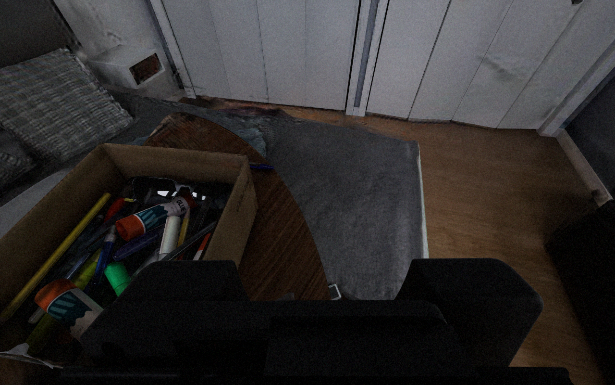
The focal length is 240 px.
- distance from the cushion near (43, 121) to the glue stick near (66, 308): 135.0 centimeters
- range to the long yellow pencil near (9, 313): 22.8 centimeters
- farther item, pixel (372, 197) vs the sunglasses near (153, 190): pixel (372, 197)
